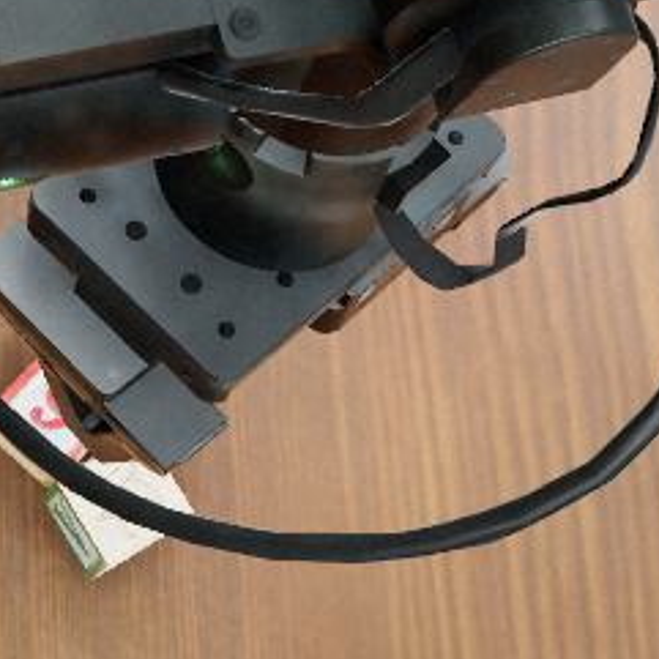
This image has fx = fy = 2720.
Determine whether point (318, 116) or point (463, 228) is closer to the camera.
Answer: Closer: point (318, 116)
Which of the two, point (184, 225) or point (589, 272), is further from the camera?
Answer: Point (589, 272).
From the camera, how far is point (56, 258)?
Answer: About 0.625 m.
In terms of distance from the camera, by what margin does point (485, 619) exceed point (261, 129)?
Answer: Approximately 0.280 m.
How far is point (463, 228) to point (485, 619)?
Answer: 0.127 m or so.
